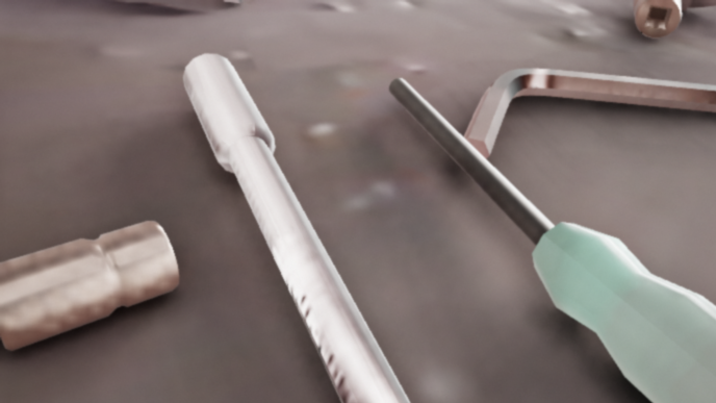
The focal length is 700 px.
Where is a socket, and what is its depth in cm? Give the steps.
Location: (120, 270)
Edge pixels: (69, 241), (95, 320)
Span in the image = sqrt((95 - 69)^2 + (320 - 241)^2) = 83 px
Physical span ≈ 1.2 cm
Depth = focal length * physical span / span in the image = 700 * 1.2 / 83 = 10.1 cm
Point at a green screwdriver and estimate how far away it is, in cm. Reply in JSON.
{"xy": [627, 301], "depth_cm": 10.1}
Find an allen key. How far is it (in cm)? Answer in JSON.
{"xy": [544, 79], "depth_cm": 18.2}
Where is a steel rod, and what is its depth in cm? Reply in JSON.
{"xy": [358, 361], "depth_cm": 9.3}
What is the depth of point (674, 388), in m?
0.09
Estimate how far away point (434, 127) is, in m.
0.15
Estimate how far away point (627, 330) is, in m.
0.10
